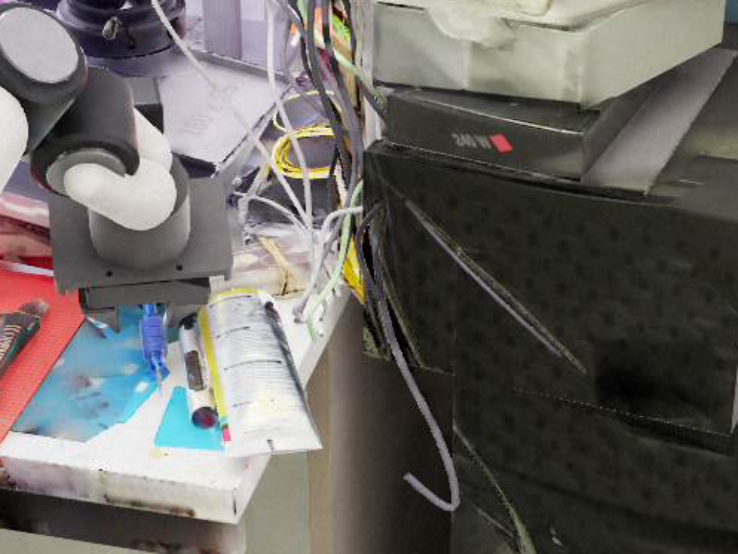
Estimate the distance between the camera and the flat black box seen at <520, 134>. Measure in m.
1.26 meters.
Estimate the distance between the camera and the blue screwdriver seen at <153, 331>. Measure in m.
1.31 meters.
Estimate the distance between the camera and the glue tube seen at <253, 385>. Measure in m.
1.24 meters.
